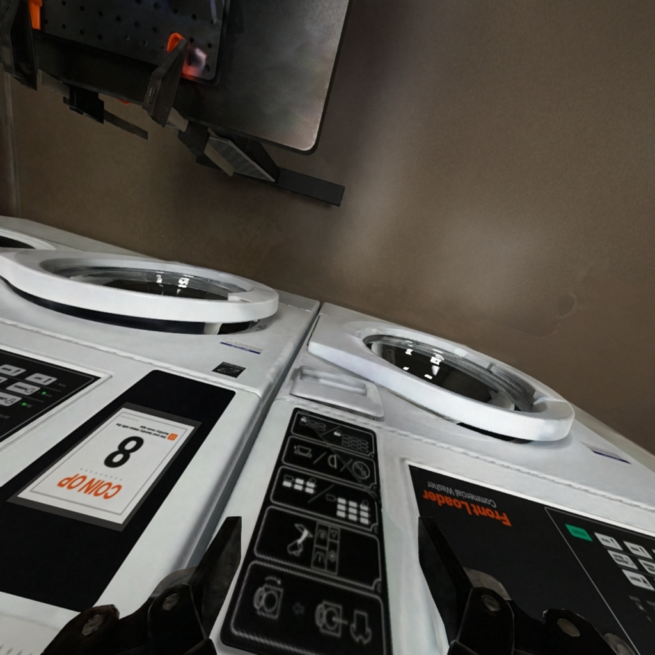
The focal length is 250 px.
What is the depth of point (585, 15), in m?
0.877
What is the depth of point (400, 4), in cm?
90.4
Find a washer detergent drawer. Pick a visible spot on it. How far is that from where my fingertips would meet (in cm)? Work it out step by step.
Where the fingertips would meet: at (329, 517), depth ≈ 13.4 cm
Washer detergent drawer: at (311, 378), depth ≈ 41.2 cm
Forward = object depth - fingertip depth = 41.2 - 13.4 = 27.8 cm
Right of the fingertips ≈ -2.8 cm
Down from the fingertips ≈ -1.7 cm
Total distance = sqrt(forward^2 + right^2 + down^2) = sqrt(27.8^2 + (-2.8)^2 + (-1.7)^2) = 28.0 cm
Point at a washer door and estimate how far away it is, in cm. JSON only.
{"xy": [489, 391], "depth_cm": 65.0}
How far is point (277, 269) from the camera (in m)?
1.166
